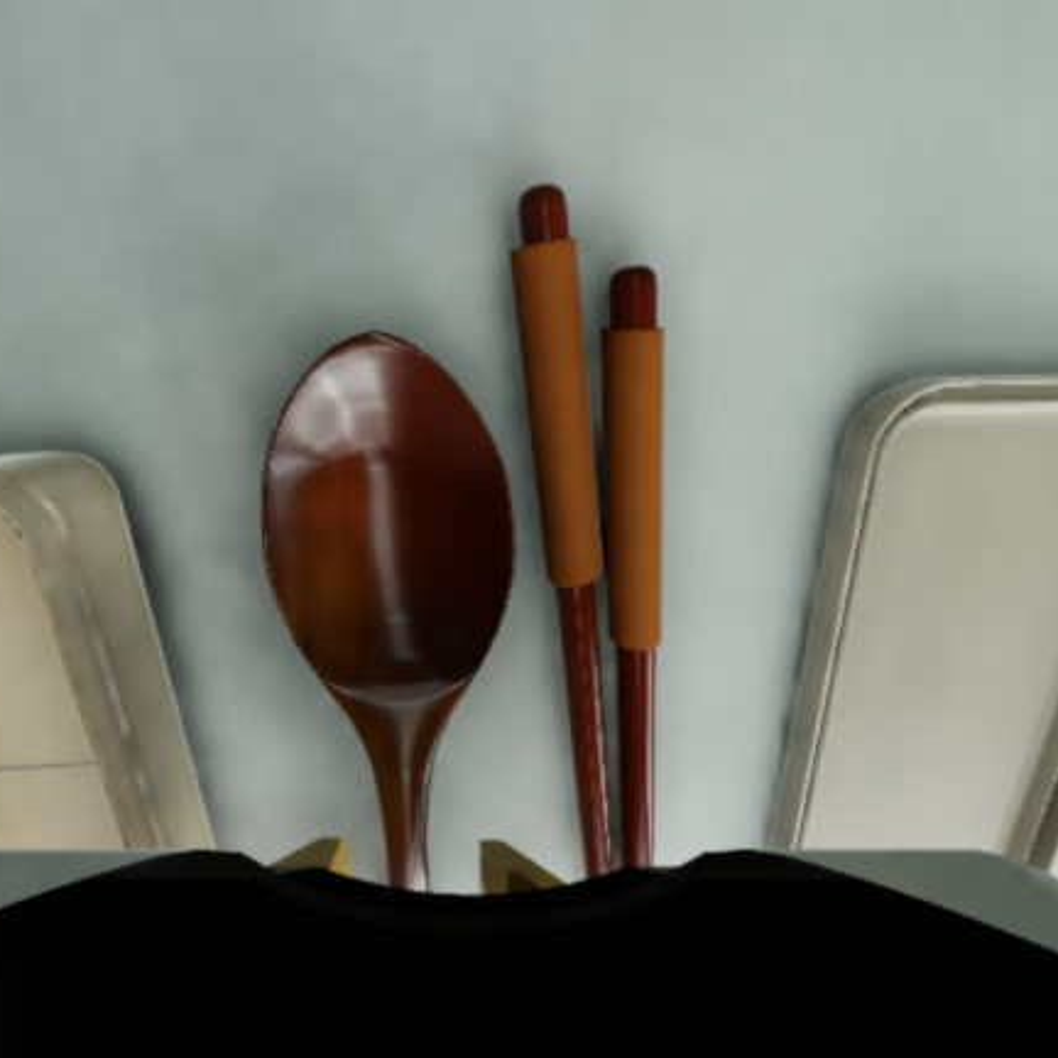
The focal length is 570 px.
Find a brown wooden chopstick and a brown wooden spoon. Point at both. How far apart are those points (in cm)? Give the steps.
Brown wooden chopstick: at (557, 424), depth ≈ 8.6 cm
Brown wooden spoon: at (380, 456), depth ≈ 9.2 cm
Difference in the image plane ≈ 2.8 cm
Depth difference = 9.2 − 8.6 = 0.6 cm
Straight-line distance = √(difference in the image plane² + depth difference²) = √(2.8² + 0.6²) = 2.9 cm
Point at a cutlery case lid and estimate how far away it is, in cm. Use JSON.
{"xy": [924, 662], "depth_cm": 10.6}
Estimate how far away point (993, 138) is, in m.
0.081
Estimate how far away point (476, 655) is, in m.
0.098
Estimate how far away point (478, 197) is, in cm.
8.4
